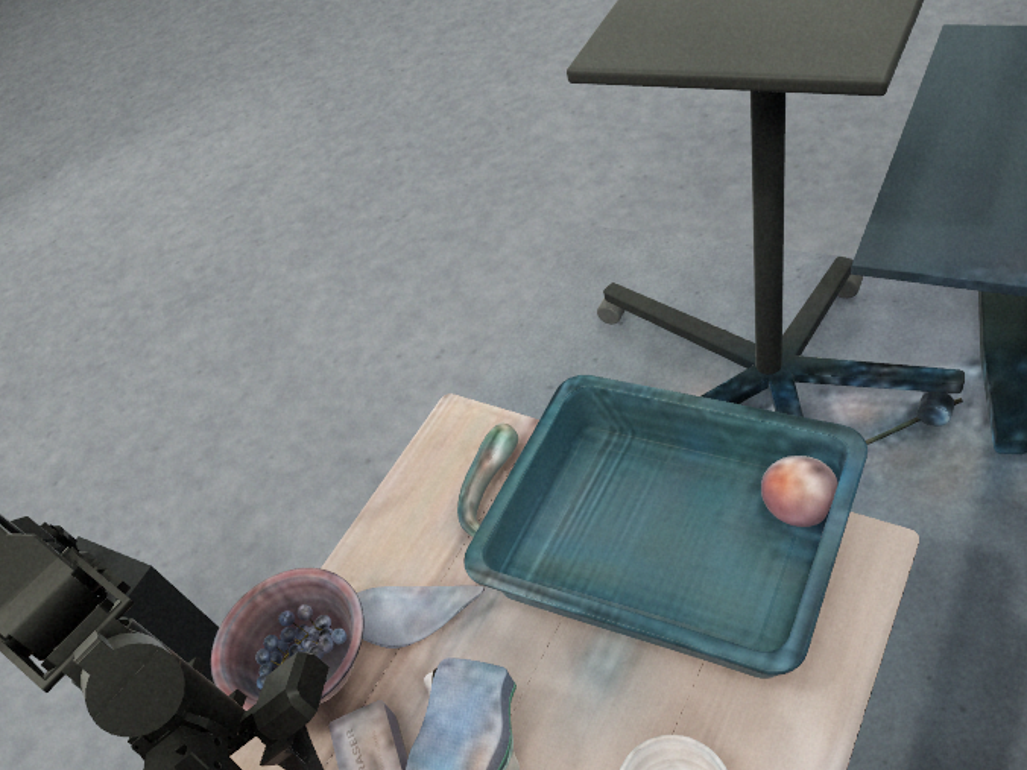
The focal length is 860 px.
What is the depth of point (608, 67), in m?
0.999
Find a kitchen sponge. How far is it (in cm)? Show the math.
Position in the image: (447, 758)
Edge pixels: (424, 719), (510, 747)
Size in the image = √((510 - 424)² + (747 - 719)²) = 90 px
Physical size ≈ 7.7 cm
Depth = focal length · physical size / size in the image = 860 · 7.7 / 90 = 73.6 cm
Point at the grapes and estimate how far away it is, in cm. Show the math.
Position in the image: (307, 638)
Edge pixels: (259, 668), (330, 618)
Size in the image = √((330 - 259)² + (668 - 618)²) = 87 px
Physical size ≈ 8.8 cm
Depth = focal length · physical size / size in the image = 860 · 8.8 / 87 = 87.0 cm
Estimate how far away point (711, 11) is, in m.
1.021
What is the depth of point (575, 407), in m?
1.003
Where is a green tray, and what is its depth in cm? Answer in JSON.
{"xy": [609, 501], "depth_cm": 96.4}
